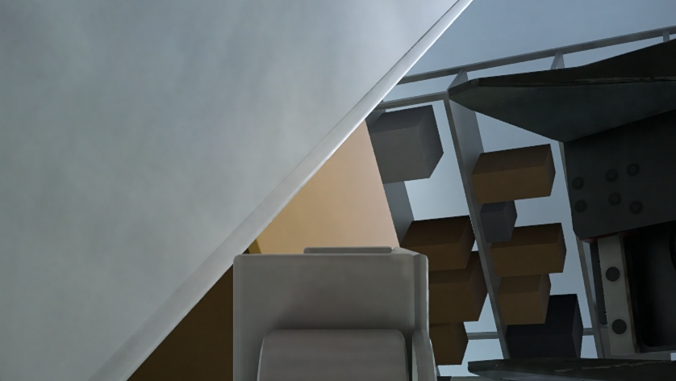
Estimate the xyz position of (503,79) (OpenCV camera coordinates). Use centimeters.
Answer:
(5.4, -3.6, 25.3)

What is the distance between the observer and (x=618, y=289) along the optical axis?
29.4 cm

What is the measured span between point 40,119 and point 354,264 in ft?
0.499

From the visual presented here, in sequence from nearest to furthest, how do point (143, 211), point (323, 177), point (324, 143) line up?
point (143, 211), point (324, 143), point (323, 177)

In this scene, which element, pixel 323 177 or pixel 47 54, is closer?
pixel 47 54

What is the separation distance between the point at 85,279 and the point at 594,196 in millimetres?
190

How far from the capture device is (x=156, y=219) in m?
0.283

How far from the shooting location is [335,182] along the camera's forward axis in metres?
1.729

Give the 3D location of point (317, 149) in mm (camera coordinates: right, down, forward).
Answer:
(-11, -21, 411)

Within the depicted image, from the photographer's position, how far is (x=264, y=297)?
122mm

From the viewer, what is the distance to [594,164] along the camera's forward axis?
30.4 centimetres

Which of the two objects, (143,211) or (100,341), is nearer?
(100,341)

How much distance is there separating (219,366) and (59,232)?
55.19 inches

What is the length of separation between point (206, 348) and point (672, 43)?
4.661 ft

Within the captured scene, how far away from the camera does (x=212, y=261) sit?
12.25 inches

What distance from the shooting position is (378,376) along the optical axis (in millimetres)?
110

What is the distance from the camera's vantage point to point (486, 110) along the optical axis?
0.270m

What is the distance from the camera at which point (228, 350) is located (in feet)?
5.121

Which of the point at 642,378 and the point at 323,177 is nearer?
the point at 642,378

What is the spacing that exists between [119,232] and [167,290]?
0.105 ft

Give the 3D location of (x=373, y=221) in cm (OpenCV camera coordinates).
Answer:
(8.8, 7.6, 191.0)

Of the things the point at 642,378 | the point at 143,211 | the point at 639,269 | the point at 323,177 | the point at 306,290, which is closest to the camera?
the point at 306,290

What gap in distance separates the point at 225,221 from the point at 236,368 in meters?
0.205
